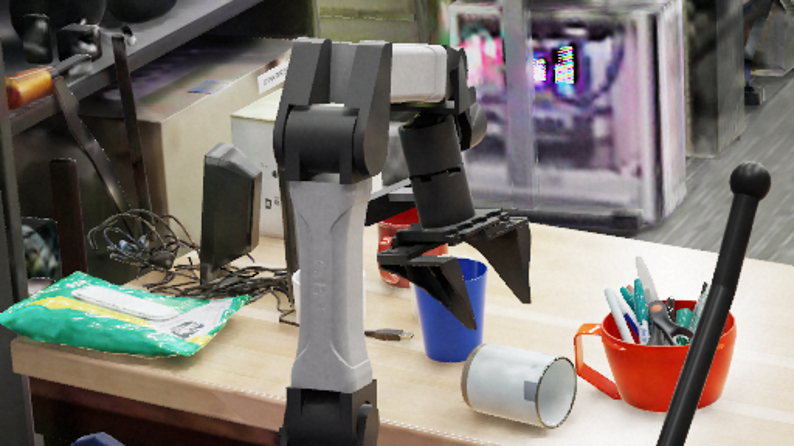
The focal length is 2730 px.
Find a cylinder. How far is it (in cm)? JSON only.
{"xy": [500, 383], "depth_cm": 272.4}
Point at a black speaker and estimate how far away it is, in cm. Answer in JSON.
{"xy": [241, 217], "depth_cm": 312.0}
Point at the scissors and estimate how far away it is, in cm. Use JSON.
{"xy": [661, 324], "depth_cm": 277.4}
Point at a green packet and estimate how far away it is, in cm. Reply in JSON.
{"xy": [131, 312], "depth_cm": 301.2}
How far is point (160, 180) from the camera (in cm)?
384.0
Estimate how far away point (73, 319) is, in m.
2.993
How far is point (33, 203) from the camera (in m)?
3.951
